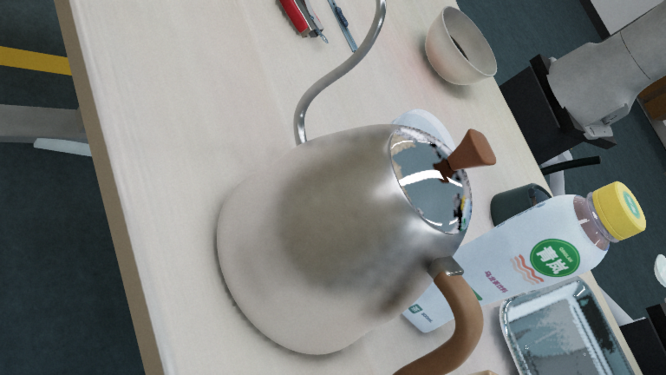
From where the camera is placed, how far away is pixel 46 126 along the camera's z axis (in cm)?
111.8

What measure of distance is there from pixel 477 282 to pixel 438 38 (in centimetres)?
40.9

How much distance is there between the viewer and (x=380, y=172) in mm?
346

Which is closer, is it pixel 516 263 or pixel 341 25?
pixel 516 263

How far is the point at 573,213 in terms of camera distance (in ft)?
1.352

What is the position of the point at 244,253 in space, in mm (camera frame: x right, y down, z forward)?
(-61, 46, 388)

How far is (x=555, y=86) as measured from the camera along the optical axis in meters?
1.056

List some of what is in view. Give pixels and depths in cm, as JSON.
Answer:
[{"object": "white bottle", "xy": [490, 262], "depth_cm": 44.9}, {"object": "silver kettle lid", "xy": [444, 180], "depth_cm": 34.8}, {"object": "silver gooseneck kettle", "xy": [282, 229], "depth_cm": 36.6}, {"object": "utility knife", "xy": [343, 23], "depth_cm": 68.0}]

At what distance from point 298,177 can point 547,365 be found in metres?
0.430

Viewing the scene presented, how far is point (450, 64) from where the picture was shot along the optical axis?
760 mm

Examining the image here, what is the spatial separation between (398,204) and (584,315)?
536mm

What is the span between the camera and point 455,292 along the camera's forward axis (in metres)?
0.345

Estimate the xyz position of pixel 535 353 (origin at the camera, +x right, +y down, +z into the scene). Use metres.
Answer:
(0.227, 0.186, 0.634)

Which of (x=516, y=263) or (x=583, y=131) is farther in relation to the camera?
(x=583, y=131)

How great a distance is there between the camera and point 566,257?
414 mm

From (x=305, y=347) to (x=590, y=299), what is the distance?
1.676ft

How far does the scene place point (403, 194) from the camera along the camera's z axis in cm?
34.1

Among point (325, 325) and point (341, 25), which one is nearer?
point (325, 325)
